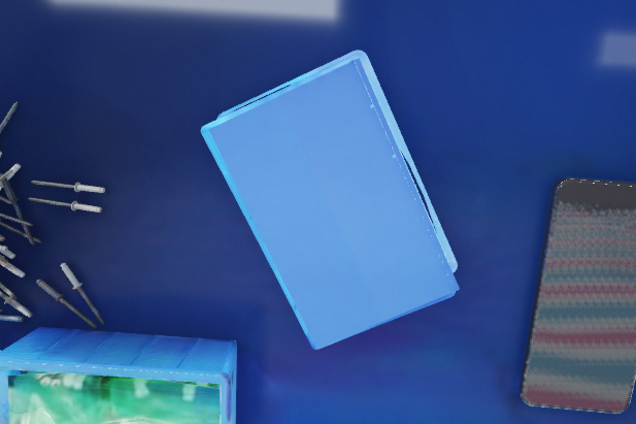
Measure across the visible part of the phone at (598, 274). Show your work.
True span ≈ 14.9 cm
Opposite edges: (576, 410), (615, 180)
Span in pixels = √((615 - 576)² + (410 - 180)²) = 233 px
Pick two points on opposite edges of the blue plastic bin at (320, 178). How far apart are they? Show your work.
True span ≈ 13.7 cm
Opposite edges: (280, 85), (390, 320)
Span in pixels = √((390 - 280)² + (320 - 85)²) = 259 px
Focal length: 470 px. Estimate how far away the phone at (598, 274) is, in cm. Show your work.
Distance = focal length × true span / span in pixels = 470 × 14.9 / 233 = 30.1 cm
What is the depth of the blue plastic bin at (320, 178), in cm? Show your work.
Distance = focal length × true span / span in pixels = 470 × 13.7 / 259 = 24.9 cm
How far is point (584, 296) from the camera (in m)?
0.292
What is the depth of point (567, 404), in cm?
30.5
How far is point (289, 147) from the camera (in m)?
0.242
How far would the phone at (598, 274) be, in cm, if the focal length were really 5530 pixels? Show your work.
Distance = focal length × true span / span in pixels = 5530 × 14.9 / 233 = 353.6 cm
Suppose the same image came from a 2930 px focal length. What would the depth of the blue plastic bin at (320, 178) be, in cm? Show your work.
Distance = focal length × true span / span in pixels = 2930 × 13.7 / 259 = 155.0 cm
